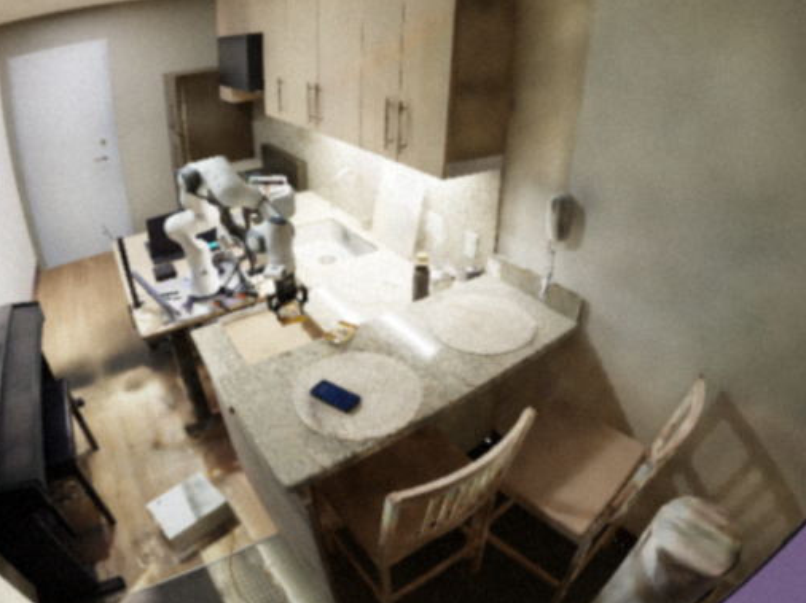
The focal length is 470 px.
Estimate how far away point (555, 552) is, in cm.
171.4
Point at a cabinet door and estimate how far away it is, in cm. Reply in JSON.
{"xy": [383, 85], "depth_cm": 173.5}
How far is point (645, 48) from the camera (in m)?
1.204
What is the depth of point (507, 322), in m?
1.663
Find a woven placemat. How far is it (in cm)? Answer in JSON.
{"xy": [397, 393], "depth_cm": 131.4}
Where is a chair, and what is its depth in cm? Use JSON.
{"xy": [567, 481], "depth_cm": 136.5}
